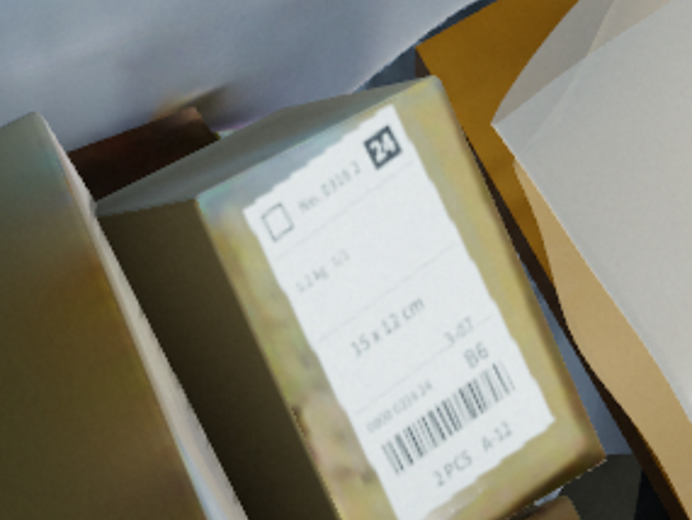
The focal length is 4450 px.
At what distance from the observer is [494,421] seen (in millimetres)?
1487

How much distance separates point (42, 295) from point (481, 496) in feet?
0.56

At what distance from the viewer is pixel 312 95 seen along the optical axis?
1.63 m

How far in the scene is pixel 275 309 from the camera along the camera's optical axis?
1.44m

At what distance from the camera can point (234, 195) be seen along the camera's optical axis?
1435 mm

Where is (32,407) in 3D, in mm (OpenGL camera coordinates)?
(-98, -46, -1392)

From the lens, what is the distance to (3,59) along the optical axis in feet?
4.87

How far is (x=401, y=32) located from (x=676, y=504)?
205 mm

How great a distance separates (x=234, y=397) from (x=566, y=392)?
0.394ft

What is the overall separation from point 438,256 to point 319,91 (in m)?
0.16

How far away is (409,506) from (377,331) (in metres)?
0.06

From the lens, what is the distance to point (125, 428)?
1.38m

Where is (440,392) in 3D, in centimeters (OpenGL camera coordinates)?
(3.1, -4.4, -147.5)

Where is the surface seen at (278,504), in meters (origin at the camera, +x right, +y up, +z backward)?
(-0.022, -0.081, -1.470)

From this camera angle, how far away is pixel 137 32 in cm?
150.9

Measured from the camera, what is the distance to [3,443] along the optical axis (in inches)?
54.63

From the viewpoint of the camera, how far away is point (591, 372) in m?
1.69
